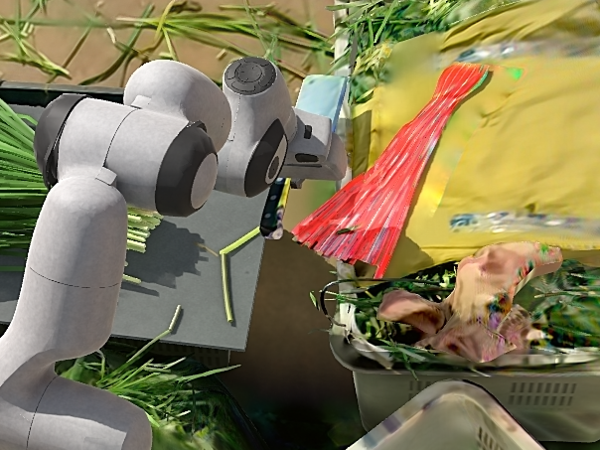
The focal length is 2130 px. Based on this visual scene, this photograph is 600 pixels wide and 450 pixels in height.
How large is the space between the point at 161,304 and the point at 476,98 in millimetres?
551

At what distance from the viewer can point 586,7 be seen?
10.553 feet

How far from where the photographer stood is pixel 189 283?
10.185 feet

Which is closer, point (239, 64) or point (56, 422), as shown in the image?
point (56, 422)

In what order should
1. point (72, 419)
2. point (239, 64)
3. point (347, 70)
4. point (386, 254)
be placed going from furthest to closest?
point (347, 70) → point (386, 254) → point (239, 64) → point (72, 419)

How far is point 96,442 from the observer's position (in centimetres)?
243.6

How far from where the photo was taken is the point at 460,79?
123.94 inches

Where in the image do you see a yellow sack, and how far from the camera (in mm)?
(578,98), 3136 mm

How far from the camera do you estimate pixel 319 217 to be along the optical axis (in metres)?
3.107

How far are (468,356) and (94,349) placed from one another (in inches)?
27.79

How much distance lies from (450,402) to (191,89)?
0.704m

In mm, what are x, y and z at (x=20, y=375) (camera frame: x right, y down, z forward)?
(-319, 172, 2435)

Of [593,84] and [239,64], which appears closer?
[239,64]

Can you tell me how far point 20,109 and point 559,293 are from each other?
88.1 centimetres

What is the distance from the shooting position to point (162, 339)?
3.059 m

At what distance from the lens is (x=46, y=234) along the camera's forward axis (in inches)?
94.05

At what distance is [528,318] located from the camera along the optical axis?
117.54 inches

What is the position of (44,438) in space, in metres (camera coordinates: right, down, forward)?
(-0.293, 0.245, 2.446)
